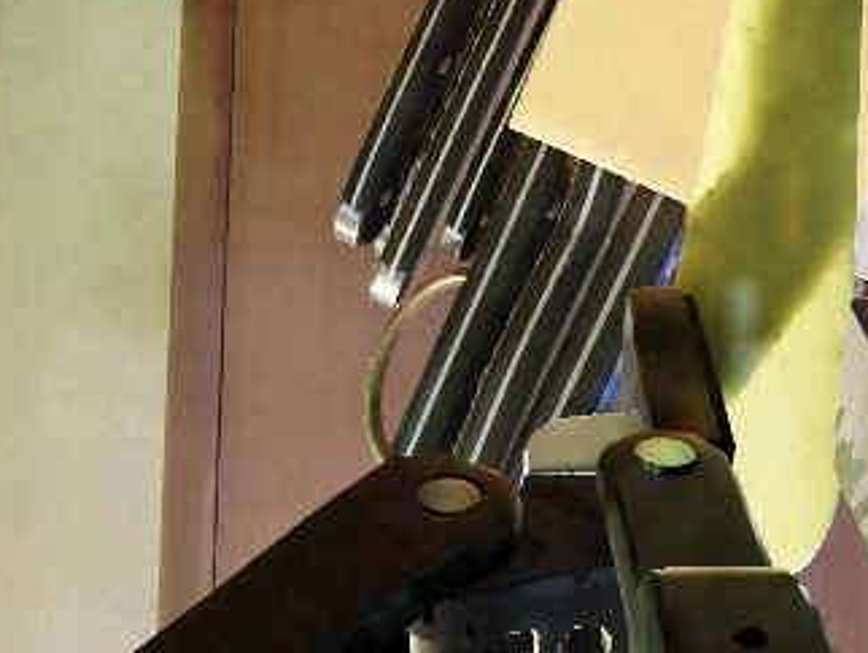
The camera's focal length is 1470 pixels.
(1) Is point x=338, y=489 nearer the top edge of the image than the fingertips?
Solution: No.
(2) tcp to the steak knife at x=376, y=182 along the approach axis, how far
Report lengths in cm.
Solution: Around 20.8 centimeters to go.
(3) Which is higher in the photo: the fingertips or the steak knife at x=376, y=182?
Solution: In the photo, the steak knife at x=376, y=182 appears higher than the fingertips.
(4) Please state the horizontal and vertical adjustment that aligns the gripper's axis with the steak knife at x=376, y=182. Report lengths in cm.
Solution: Move 5.9 centimeters left and 4.5 centimeters down.
